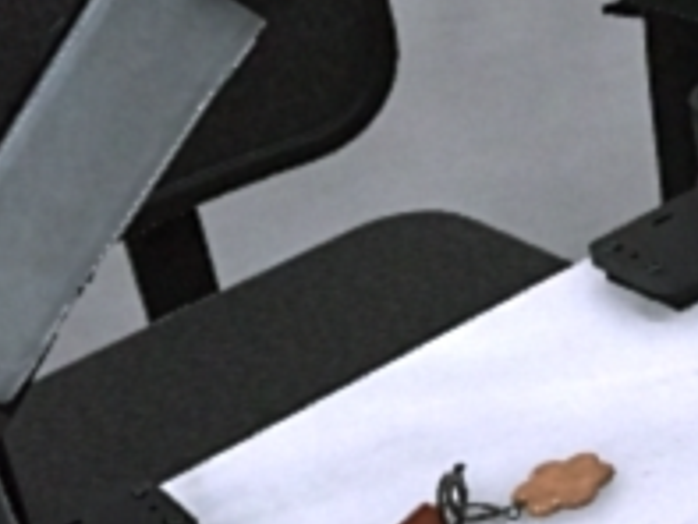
the keychain located at (x=579, y=483) distance from viewpoint	30.3 inches.
proximity winner the point at (x=132, y=37) vs the point at (x=387, y=493)	The point at (x=132, y=37).
the point at (x=8, y=231) range from camera	26.1 inches.
the point at (x=533, y=341) depth estimate	35.7 inches.
the point at (x=373, y=447) z-depth	33.6 inches.
the point at (x=550, y=214) distance from viewpoint	100.0 inches.
measured distance the point at (x=239, y=139) to the keychain located at (x=579, y=483)	32.4 inches.
sensor-to-point at (x=239, y=139) distance	60.8 inches.
